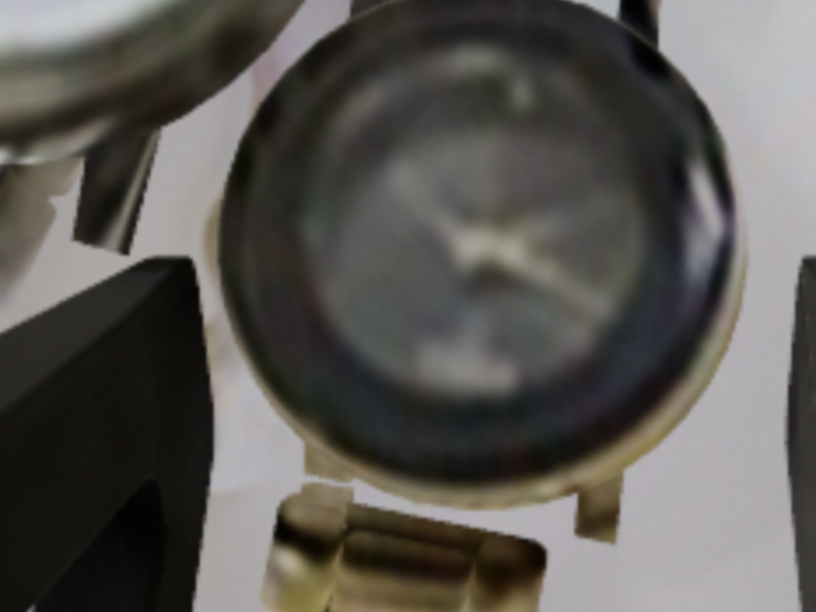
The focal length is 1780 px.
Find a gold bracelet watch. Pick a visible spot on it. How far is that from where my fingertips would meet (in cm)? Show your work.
Where the fingertips would meet: pixel (499, 343), depth ≈ 11.2 cm
Gold bracelet watch: pixel (513, 187), depth ≈ 10.6 cm
Forward = object depth - fingertip depth = 10.6 - 11.2 = -0.6 cm
Right of the fingertips ≈ 0.1 cm
Down from the fingertips ≈ -1.0 cm
Straight-line distance = √(forward² + right² + down²) = √((-0.6)² + 0.1² + (-1.0)²) = 1.2 cm
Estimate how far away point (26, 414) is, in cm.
7.6
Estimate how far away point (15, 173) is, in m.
0.113
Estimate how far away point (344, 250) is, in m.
0.106
